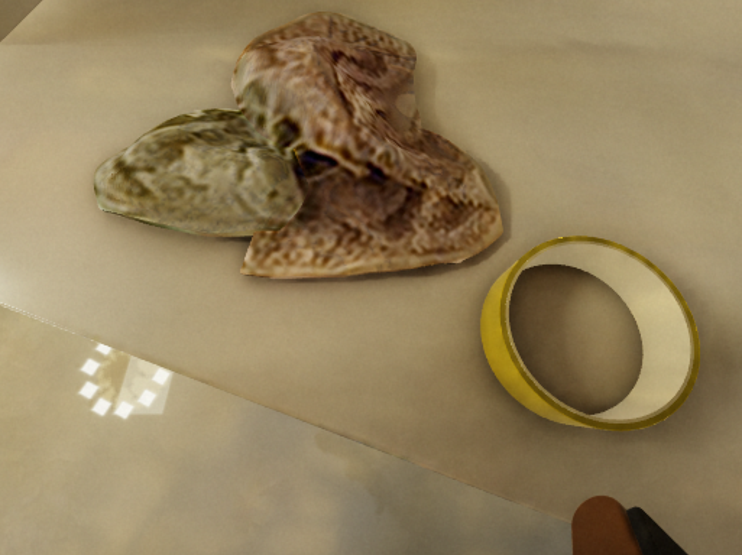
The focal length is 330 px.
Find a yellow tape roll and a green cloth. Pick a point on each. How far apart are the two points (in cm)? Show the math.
Yellow tape roll: pixel (673, 388), depth ≈ 13.0 cm
Green cloth: pixel (195, 164), depth ≈ 15.1 cm
Offset in the image plane ≈ 22.1 cm
Depth offset = 15.1 − 13.0 = 2.1 cm
Distance = √(offset in the image plane² + depth offset²) = √(22.1² + 2.1²) = 22.2 cm
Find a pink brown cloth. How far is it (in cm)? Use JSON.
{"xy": [391, 218], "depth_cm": 16.2}
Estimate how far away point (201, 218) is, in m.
0.161
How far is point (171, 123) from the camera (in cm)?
16.4
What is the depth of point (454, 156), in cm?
17.7
